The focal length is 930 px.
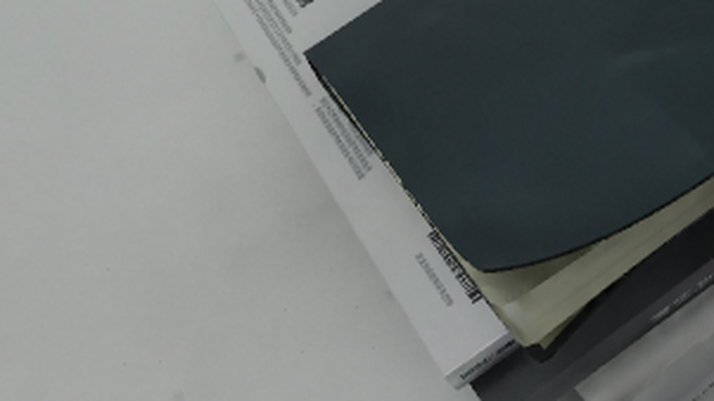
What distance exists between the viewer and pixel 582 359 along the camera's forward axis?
27.1cm

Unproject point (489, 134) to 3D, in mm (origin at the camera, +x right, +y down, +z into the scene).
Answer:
(33, -16, 227)

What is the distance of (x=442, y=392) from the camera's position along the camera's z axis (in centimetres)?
32.2

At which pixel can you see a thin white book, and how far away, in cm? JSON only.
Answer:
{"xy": [710, 331], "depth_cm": 27.7}

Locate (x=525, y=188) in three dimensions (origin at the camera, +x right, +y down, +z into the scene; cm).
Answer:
(3.8, -0.3, 20.7)

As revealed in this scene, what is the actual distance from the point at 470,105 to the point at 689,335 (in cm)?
10.7

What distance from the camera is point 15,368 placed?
39.3 cm

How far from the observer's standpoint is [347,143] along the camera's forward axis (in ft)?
1.043

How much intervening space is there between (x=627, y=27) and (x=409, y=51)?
0.227 ft

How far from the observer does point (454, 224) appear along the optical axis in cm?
20.9

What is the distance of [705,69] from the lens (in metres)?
0.203

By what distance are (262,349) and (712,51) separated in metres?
0.210

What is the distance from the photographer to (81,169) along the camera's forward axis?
0.429 m

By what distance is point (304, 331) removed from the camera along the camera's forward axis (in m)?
0.353

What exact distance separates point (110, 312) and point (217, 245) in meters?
0.049
